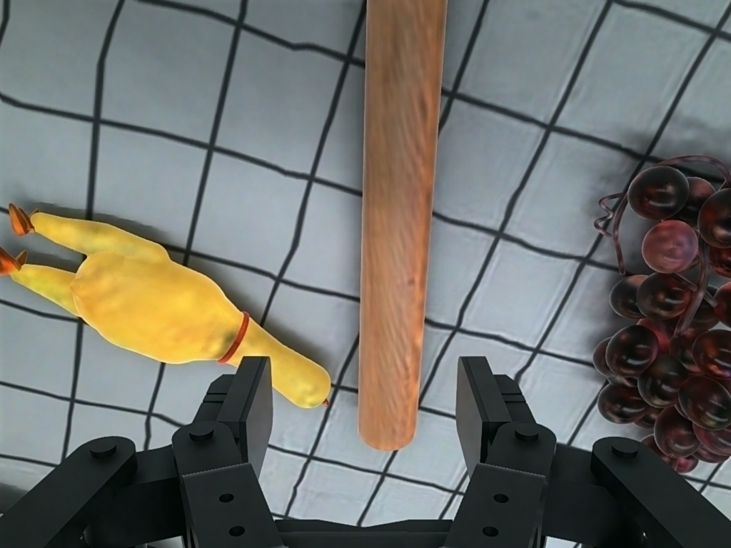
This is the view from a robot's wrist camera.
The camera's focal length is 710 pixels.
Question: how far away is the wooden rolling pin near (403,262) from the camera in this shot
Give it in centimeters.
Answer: 25.6

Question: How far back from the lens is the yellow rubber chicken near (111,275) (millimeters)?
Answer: 262

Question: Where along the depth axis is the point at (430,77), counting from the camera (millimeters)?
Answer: 224

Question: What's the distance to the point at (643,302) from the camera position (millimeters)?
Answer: 268

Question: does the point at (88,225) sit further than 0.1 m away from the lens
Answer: Yes

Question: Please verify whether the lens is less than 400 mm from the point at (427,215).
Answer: Yes

